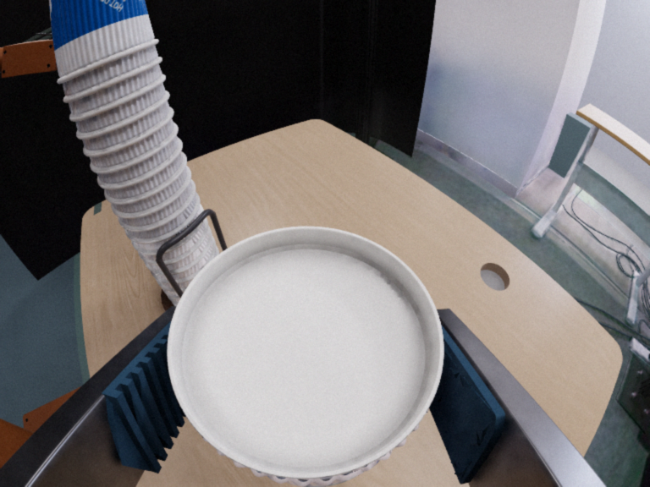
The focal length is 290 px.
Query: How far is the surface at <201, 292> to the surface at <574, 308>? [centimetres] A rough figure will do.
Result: roughly 47 cm
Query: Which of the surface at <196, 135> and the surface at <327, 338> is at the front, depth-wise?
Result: The surface at <327, 338>, it seems.
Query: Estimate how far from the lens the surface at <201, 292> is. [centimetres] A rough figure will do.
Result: Roughly 6 cm from the viewpoint.
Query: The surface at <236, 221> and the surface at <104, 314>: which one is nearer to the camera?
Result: The surface at <104, 314>, I think.
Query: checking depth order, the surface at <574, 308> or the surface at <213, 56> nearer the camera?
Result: The surface at <574, 308> is closer to the camera.
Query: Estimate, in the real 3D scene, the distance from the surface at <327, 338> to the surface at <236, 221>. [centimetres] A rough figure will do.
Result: It's about 39 cm.
